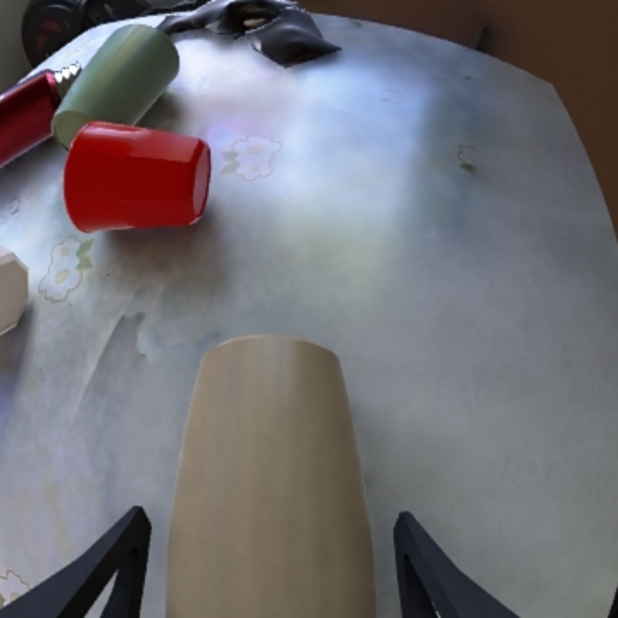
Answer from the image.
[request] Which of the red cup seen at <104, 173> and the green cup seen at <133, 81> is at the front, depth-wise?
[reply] The red cup
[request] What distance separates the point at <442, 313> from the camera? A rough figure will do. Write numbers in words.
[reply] Seven inches
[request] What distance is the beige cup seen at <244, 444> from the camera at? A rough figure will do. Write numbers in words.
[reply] Three inches
